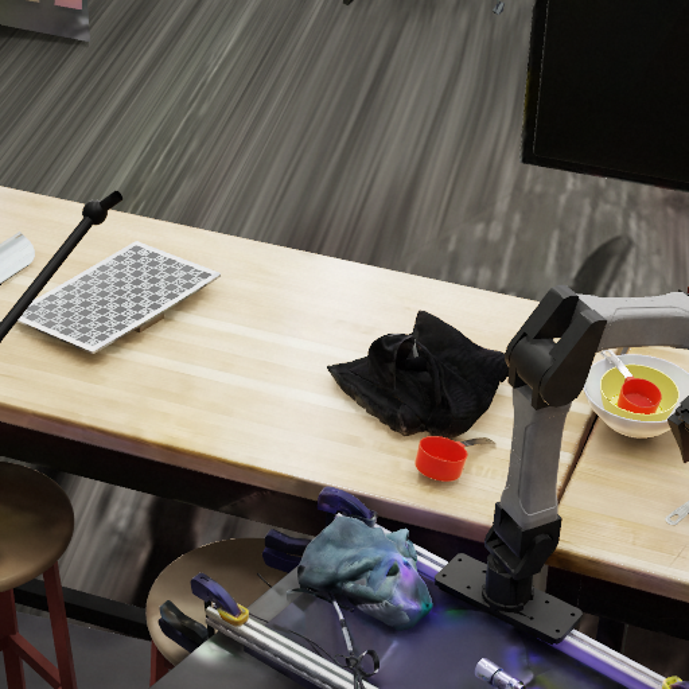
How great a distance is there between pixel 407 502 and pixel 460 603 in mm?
186

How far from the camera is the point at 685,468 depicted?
260.1cm

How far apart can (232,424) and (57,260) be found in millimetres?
492

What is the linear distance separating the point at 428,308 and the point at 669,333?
77.8cm

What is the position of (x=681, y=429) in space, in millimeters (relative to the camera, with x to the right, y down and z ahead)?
(462, 117, 2404)

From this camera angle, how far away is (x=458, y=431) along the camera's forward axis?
8.631 feet

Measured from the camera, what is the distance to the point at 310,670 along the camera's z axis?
2.260 m

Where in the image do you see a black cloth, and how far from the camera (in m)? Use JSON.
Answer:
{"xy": [393, 377], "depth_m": 2.666}

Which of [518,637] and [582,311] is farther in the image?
[518,637]

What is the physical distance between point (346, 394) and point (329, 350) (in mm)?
125

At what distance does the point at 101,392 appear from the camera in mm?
2722

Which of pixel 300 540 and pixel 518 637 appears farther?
pixel 300 540

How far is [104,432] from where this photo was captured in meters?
2.645

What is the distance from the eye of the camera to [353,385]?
2706 mm

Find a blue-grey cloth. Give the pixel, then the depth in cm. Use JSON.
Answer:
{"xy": [353, 565], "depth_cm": 236.1}

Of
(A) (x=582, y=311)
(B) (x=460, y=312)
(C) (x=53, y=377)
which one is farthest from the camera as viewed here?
(B) (x=460, y=312)

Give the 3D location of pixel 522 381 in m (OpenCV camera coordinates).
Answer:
(0.223, 0.046, 2.196)

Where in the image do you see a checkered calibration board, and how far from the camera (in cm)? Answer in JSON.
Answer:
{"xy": [154, 273], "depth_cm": 296.4}

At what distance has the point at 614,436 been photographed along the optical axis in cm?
266.3

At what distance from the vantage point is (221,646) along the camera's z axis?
2338 mm

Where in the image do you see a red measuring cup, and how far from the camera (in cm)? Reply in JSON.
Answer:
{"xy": [634, 396], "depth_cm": 268.0}
